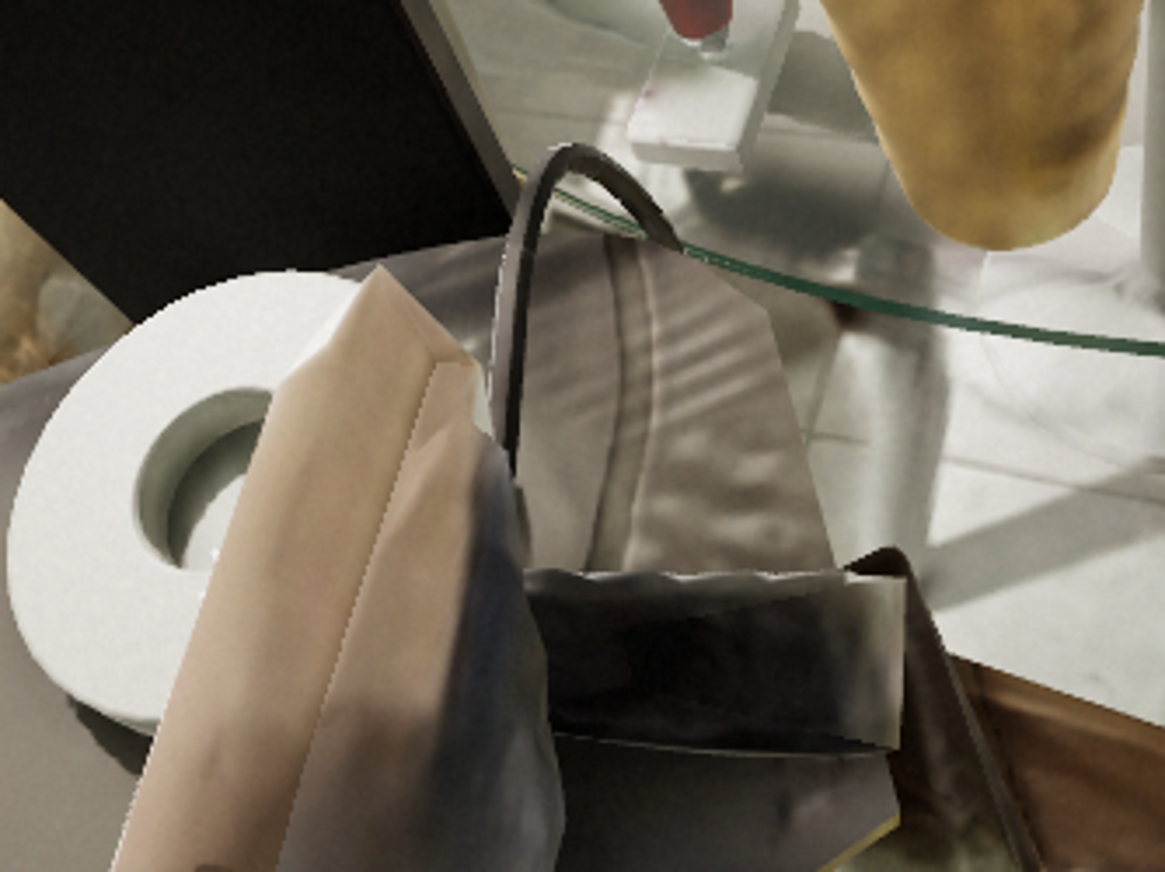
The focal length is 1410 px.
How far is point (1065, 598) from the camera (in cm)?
105.9
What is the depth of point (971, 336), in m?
1.202
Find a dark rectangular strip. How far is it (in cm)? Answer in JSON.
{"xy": [612, 671], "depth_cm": 16.3}
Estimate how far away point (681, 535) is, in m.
0.204
